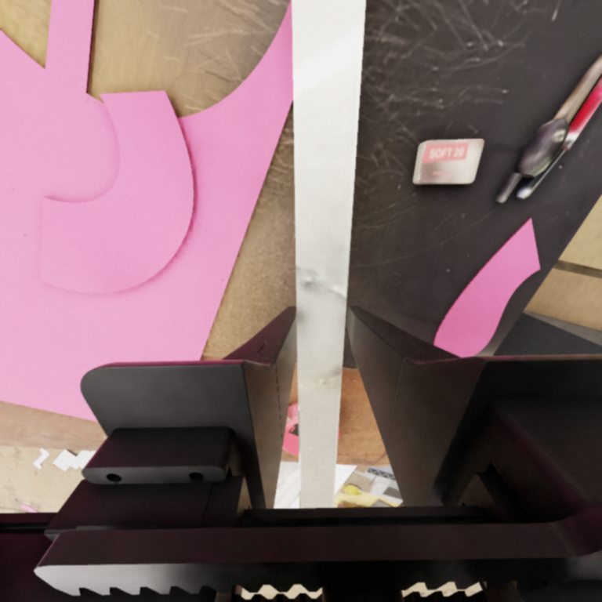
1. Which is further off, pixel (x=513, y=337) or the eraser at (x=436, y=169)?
Pixel (x=513, y=337).
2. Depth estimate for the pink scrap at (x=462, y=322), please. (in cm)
About 17.4 cm.
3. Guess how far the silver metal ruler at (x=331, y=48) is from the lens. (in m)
About 0.077 m.
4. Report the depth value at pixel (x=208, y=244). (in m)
About 0.143 m.
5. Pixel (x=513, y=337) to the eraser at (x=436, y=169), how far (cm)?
About 24.7 cm.
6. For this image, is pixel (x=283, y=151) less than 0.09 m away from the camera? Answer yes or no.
No.
